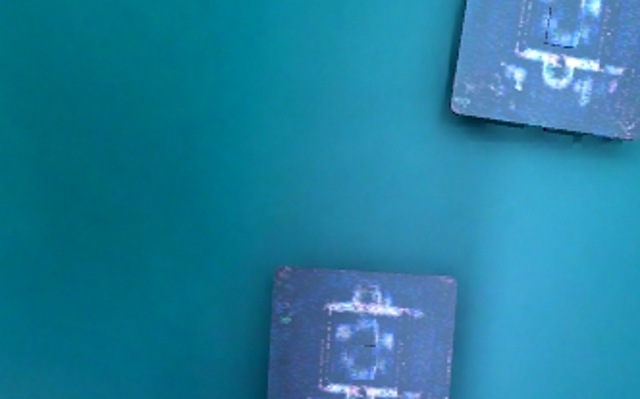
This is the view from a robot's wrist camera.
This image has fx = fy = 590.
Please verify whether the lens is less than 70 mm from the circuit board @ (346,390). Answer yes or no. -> No.
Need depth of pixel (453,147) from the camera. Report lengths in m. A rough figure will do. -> 0.12 m.
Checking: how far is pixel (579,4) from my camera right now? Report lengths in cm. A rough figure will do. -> 12 cm.
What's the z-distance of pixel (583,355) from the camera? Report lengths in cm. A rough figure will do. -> 12 cm.
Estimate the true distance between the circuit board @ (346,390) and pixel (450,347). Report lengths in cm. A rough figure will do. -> 2 cm.
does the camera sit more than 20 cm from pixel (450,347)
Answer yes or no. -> No.
